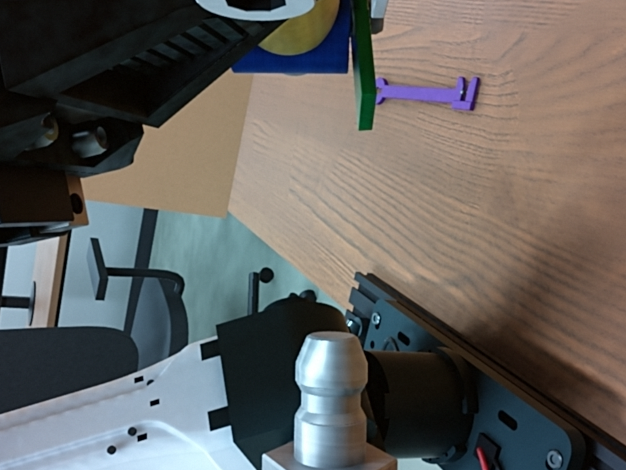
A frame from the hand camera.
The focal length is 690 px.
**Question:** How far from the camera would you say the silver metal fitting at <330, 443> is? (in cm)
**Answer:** 8.3

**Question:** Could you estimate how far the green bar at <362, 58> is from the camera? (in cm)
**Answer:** 18.6

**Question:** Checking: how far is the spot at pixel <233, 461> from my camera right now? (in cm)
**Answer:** 35.0

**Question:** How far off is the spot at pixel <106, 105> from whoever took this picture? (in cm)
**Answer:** 14.6

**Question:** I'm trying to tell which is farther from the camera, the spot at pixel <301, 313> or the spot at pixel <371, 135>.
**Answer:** spot at pixel <371, 135>

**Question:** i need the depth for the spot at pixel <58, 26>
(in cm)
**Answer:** 12.0

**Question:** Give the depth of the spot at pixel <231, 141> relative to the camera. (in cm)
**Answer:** 89.4

